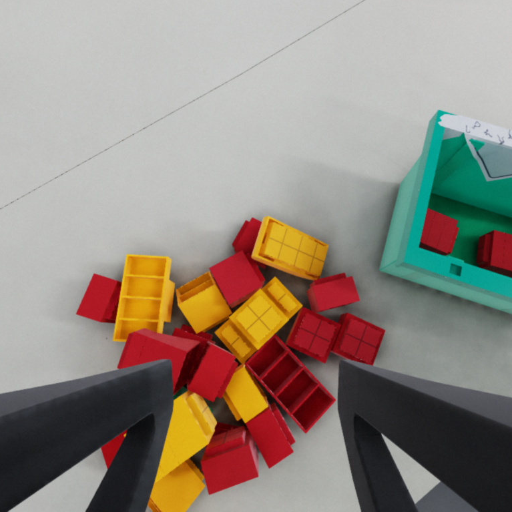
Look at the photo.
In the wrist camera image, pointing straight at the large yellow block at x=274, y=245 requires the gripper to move up.
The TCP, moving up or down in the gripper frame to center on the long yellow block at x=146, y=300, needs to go 2.7 centimetres down.
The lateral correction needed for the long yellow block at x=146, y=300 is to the left.
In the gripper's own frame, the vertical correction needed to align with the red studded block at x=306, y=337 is 5.4 centimetres down.
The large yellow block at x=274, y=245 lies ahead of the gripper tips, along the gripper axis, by 15.7 centimetres.
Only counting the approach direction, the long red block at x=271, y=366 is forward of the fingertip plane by 14.4 centimetres.
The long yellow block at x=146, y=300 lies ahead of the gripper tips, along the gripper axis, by 15.8 centimetres.
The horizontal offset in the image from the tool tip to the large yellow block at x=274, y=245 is 1.0 centimetres right.
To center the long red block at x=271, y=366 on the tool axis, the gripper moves 0.8 centimetres right and 7.3 centimetres down.
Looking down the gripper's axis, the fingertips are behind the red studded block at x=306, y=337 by 15.1 centimetres.
